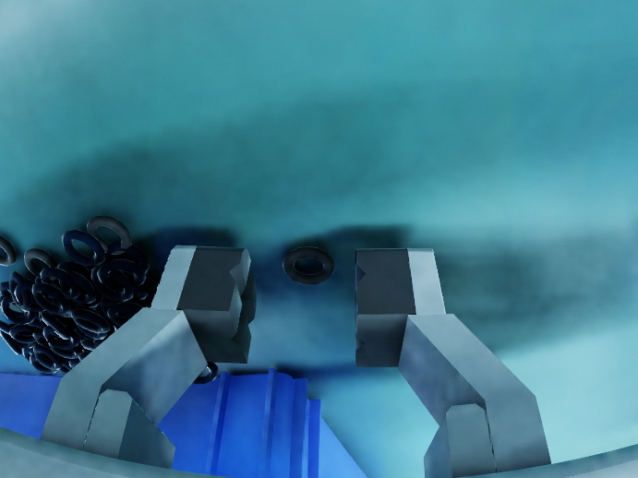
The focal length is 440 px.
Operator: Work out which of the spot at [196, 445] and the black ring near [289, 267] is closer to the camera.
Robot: black ring near [289, 267]
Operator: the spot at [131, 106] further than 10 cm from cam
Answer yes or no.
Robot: No.
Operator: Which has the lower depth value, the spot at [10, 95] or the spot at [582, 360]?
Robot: spot at [10, 95]
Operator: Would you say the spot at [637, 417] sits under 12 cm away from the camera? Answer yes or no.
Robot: No.
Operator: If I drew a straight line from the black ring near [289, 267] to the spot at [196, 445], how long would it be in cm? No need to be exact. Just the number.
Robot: 7
